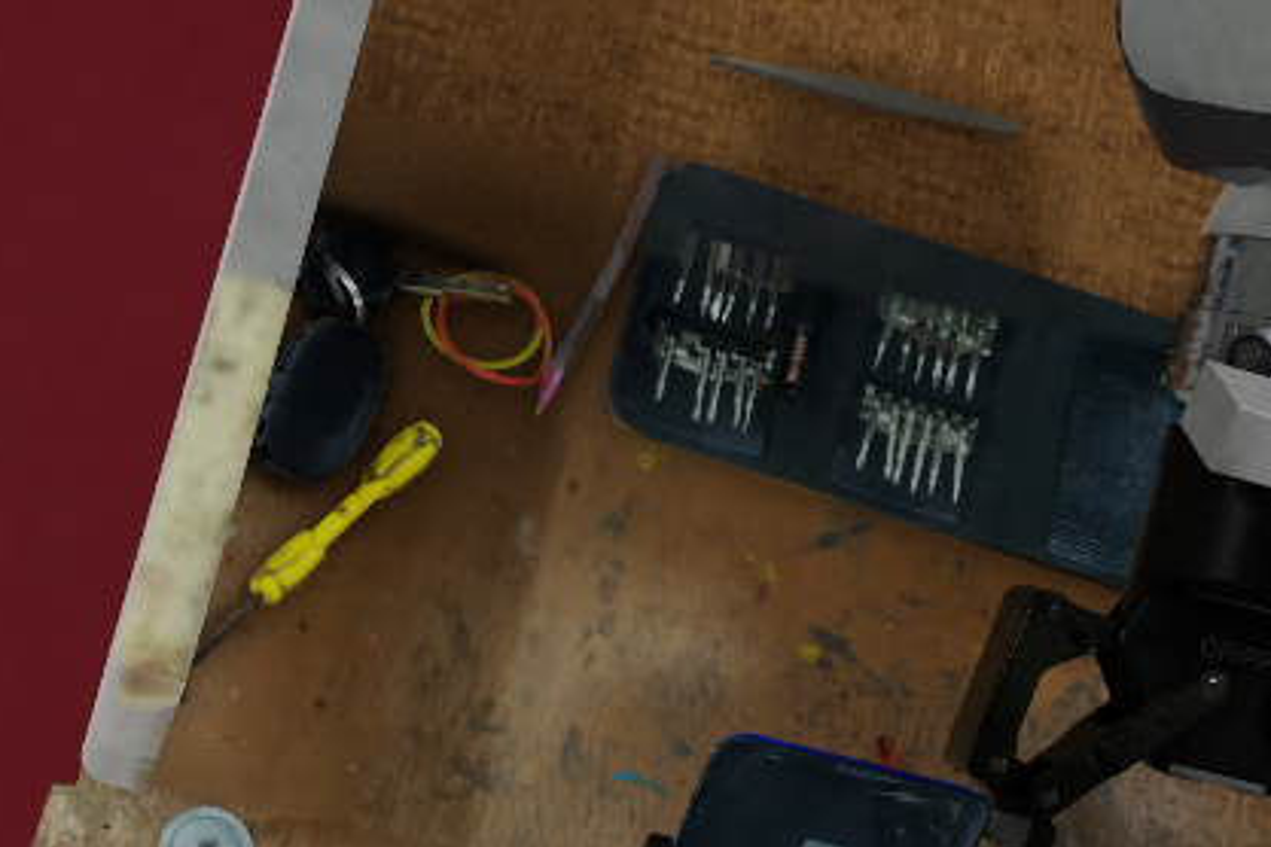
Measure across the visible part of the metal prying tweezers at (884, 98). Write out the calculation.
Physical size: about 11.9 cm
Edges: (710, 55), (1017, 132)
Size in the image = sqrt((1017 - 710)^2 + (132 - 55)^2) = 317 px
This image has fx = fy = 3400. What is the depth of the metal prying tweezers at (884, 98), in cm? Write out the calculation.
Distance = focal length * physical size / size in the image = 3400 * 11.9 / 317 = 127.6 cm
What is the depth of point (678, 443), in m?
1.19
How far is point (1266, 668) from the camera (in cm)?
99.3
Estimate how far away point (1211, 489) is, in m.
0.97
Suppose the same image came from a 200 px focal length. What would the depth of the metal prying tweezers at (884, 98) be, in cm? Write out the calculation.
Distance = focal length * physical size / size in the image = 200 * 11.9 / 317 = 7.5 cm
